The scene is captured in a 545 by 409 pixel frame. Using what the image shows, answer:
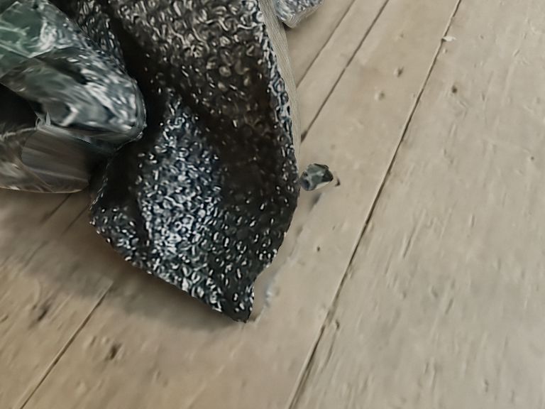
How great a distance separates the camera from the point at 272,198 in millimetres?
358

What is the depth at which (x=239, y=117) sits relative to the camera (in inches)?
13.70

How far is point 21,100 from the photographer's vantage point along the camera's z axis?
288 mm

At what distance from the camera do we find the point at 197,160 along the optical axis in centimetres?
35.7

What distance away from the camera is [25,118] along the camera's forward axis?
27.1 cm

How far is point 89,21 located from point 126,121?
0.313 ft

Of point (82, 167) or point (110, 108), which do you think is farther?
point (82, 167)

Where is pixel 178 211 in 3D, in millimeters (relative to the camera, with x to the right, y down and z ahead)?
(-90, 6, 354)

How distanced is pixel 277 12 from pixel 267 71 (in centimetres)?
20.1

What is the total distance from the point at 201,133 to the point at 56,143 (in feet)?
0.401

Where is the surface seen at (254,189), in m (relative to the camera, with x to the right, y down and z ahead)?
(-0.018, -0.014, 0.366)

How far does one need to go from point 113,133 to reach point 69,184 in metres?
0.116

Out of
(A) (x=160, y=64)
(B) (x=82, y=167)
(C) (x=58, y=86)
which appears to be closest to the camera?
(C) (x=58, y=86)

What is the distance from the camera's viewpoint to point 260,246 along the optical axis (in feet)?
1.120

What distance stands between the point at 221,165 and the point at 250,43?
0.114m

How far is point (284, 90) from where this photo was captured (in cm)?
31.8

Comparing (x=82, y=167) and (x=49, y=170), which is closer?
(x=49, y=170)

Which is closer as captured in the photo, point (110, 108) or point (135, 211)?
point (110, 108)

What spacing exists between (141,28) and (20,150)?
0.469ft

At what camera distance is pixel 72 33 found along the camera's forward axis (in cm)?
32.1

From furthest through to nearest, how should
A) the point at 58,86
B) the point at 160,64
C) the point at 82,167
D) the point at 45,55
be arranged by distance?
the point at 82,167 → the point at 160,64 → the point at 45,55 → the point at 58,86

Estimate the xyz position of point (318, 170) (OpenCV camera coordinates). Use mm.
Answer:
(49, -36, 387)

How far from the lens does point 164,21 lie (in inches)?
12.47
